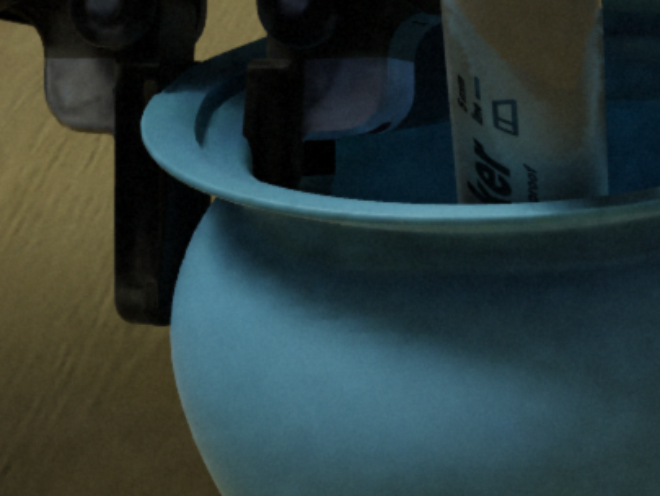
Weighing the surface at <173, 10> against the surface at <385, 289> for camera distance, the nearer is the surface at <385, 289>.
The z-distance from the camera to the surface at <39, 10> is 346 mm.
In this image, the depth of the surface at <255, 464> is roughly 311 mm.
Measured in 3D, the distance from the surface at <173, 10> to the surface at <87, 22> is 15 mm.
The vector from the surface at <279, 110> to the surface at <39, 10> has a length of 40 mm.
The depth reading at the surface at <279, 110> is 332 mm.
